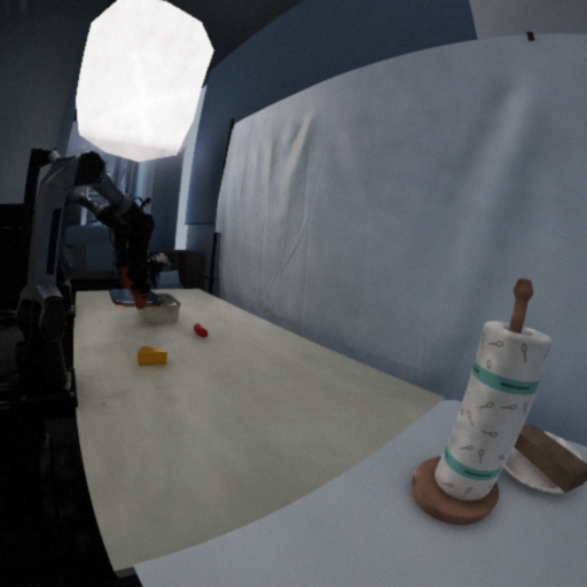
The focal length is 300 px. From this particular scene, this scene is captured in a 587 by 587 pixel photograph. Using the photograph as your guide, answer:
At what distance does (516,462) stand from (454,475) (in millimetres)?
194

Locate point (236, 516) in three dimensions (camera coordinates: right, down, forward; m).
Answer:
(-0.066, 0.258, 0.273)

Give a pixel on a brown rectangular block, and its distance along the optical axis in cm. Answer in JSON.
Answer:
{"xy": [526, 443], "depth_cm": 34.4}

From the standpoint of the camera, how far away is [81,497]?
65.6 centimetres

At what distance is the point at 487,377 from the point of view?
266 millimetres

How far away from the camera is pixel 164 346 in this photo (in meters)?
0.753

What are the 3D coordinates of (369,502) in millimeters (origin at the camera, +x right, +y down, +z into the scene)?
(97, 265, 303)

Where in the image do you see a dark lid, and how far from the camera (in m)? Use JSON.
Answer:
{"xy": [125, 295], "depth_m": 0.806}

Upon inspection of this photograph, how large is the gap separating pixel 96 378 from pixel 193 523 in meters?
0.407

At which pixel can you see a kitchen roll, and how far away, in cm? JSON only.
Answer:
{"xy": [495, 433], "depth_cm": 25.1}

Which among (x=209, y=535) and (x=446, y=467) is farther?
(x=446, y=467)

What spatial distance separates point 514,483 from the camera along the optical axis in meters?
0.301

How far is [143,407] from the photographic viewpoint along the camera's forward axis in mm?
460

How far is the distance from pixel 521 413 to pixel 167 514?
412 millimetres

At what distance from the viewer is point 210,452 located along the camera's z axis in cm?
38.3

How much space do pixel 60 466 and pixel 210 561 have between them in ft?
3.436

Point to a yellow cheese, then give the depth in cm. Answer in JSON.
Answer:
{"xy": [155, 355], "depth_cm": 63.0}

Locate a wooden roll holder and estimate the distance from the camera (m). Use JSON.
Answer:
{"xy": [424, 478], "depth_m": 0.321}

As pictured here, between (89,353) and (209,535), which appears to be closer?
(209,535)

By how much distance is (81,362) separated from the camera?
561 mm

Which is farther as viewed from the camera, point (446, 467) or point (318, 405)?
point (318, 405)

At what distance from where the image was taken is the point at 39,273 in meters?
0.363
